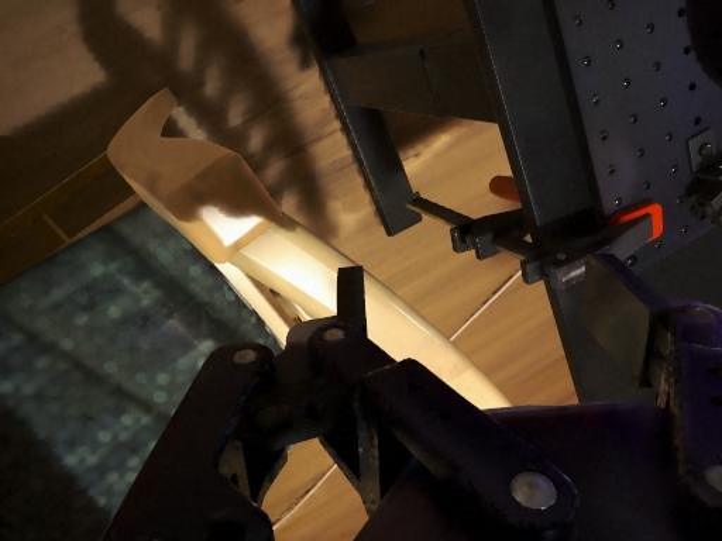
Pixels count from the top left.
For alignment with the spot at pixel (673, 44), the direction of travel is right.
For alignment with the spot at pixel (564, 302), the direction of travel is right.
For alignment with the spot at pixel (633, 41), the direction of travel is right.
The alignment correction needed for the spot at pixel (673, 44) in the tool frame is 182 mm right and 59 mm up.
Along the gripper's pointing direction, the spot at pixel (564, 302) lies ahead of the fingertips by 228 mm.
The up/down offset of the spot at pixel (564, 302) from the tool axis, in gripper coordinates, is 123 mm down.
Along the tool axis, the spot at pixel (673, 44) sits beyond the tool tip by 244 mm.
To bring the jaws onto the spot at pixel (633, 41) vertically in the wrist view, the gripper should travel 61 mm up.
